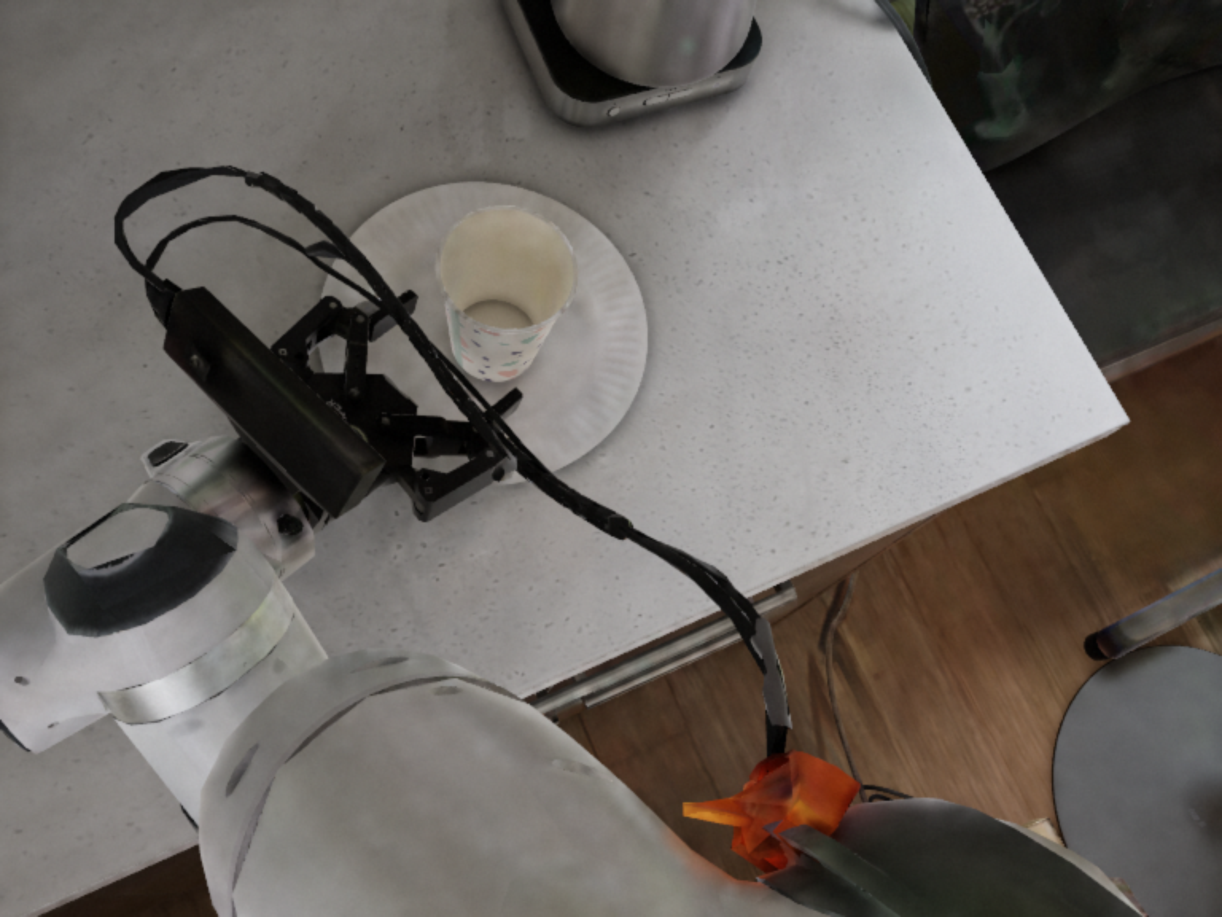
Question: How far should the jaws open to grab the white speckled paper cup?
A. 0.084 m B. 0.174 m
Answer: A.

